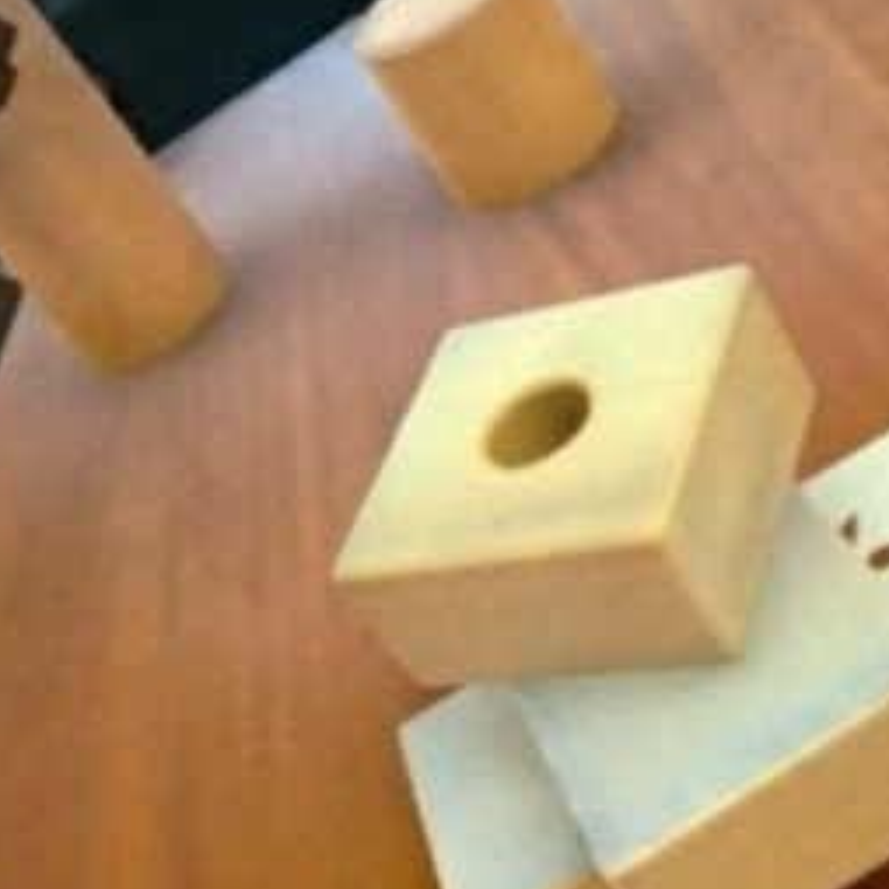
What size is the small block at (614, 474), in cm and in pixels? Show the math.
Real size ≈ 3.5 cm
Edges: (368, 493), (797, 460)
Apparent size = √((797 − 368)² + (493 − 460)²) = 430 px
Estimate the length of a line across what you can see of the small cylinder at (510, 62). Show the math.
Real size ≈ 2.8 cm
Edges: (405, 125), (570, 27)
Apparent size = √((570 − 405)² + (125 − 27)²) = 192 px
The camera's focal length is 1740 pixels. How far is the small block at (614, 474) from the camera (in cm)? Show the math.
Distance from the camera = focal length × real size / apparent size = 1740 × 3.5 / 430 = 14.2 cm
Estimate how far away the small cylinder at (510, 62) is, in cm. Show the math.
Distance from the camera = focal length × real size / apparent size = 1740 × 2.8 / 192 = 25.4 cm
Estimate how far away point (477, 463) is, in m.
0.14
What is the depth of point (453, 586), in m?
0.14
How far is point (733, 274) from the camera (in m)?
0.14
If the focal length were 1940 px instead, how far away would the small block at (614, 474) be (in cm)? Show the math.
Distance from the camera = focal length × real size / apparent size = 1940 × 3.5 / 430 = 15.8 cm
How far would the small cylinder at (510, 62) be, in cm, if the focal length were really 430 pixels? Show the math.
Distance from the camera = focal length × real size / apparent size = 430 × 2.8 / 192 = 6.3 cm
